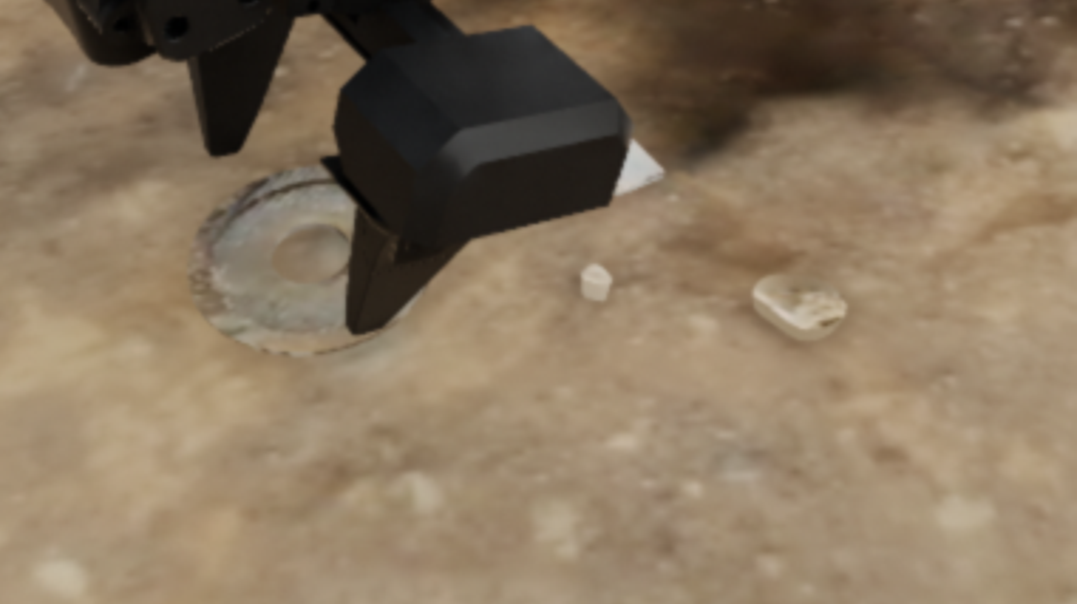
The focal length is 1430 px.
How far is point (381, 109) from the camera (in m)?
0.32
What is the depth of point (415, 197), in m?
0.31
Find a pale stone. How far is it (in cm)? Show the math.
Pixel: (780, 304)
Endpoints: (753, 307), (847, 307)
Apparent span = 847 - 753 = 94 px
True span ≈ 2.5 cm
Depth = focal length · true span / apparent span = 1430 · 2.5 / 94 = 38.0 cm
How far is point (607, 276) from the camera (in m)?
0.41
